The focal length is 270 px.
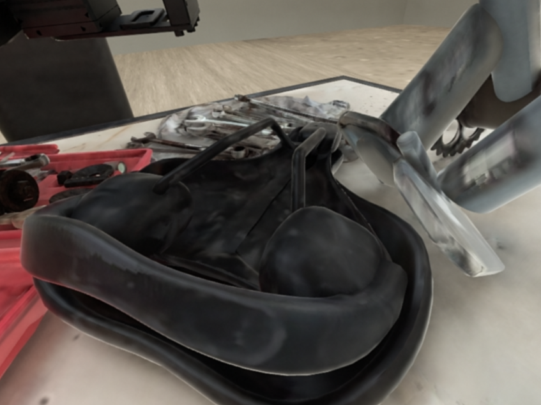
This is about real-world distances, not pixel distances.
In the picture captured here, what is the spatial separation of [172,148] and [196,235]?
190 millimetres

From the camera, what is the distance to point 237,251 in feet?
0.496

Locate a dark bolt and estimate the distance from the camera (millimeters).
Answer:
[2,190], 198 millimeters

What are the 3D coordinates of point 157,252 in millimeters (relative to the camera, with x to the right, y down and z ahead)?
(-55, 25, 138)

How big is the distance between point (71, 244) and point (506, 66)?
0.280 metres

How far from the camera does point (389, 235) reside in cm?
13.5

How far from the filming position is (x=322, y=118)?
352 millimetres

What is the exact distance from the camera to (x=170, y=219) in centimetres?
14.1

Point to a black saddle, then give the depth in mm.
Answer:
[335, 308], 79 mm

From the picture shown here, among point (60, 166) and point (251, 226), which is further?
point (60, 166)

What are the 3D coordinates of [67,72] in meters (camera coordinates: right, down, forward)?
(-0.291, -0.188, 0.416)

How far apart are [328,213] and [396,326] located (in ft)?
0.171

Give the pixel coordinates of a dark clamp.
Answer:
(80, 182)

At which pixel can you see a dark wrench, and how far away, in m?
(147, 139), 0.338 m

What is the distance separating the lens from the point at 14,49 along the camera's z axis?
14.88 inches

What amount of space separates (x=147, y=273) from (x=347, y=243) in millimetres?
73

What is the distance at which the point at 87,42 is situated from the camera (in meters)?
0.412

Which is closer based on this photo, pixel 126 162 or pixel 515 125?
pixel 515 125

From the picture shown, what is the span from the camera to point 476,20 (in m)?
0.171

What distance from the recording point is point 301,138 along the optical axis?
0.248 meters

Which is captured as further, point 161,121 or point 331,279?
point 161,121
